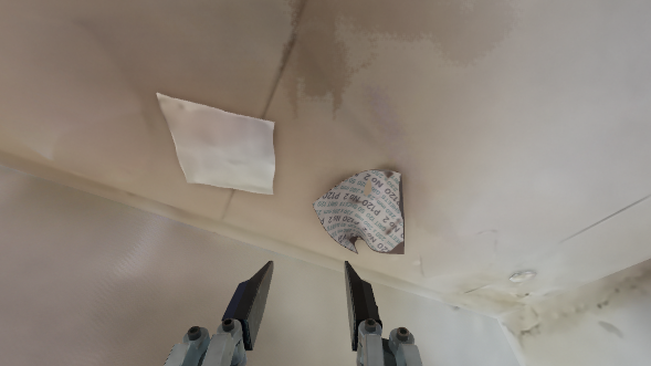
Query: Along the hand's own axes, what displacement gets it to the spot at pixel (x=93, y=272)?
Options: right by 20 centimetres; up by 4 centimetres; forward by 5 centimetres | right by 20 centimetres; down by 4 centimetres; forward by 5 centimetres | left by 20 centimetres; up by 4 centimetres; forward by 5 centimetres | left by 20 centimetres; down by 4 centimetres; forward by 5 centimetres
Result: left by 20 centimetres; down by 4 centimetres; forward by 5 centimetres
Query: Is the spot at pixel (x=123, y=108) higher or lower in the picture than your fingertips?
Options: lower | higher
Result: higher
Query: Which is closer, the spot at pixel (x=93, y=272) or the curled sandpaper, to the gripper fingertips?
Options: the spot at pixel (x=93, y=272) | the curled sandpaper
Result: the curled sandpaper
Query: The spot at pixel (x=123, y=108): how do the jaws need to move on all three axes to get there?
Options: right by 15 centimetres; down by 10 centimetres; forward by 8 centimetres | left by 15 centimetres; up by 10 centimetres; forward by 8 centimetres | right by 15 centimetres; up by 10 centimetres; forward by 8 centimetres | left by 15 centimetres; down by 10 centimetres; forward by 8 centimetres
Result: left by 15 centimetres; up by 10 centimetres; forward by 8 centimetres
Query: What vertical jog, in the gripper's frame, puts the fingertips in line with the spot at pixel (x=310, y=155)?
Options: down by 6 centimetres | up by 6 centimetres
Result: up by 6 centimetres
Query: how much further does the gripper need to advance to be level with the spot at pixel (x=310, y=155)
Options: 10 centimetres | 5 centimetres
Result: 10 centimetres
